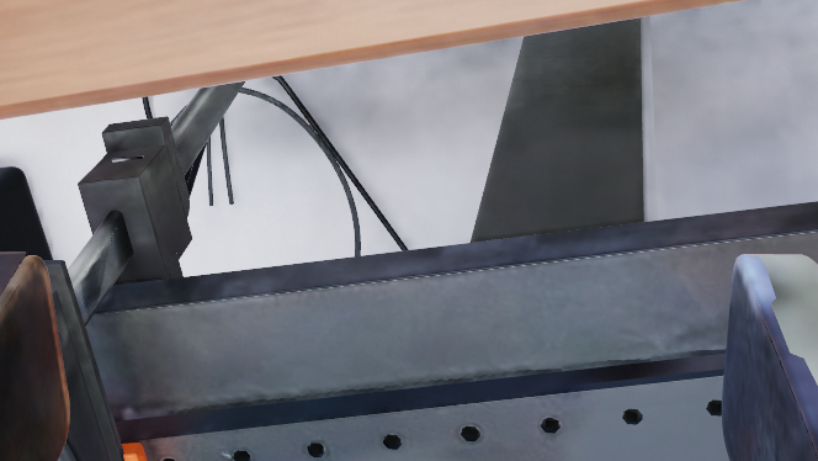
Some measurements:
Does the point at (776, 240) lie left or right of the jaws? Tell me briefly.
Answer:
Right for the point at (776, 240).
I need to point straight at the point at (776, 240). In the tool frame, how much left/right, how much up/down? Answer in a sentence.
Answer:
Shift 9.9 centimeters to the right and 10.8 centimeters down.
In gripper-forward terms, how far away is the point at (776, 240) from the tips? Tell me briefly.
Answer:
20.6 centimeters in the pointing direction.
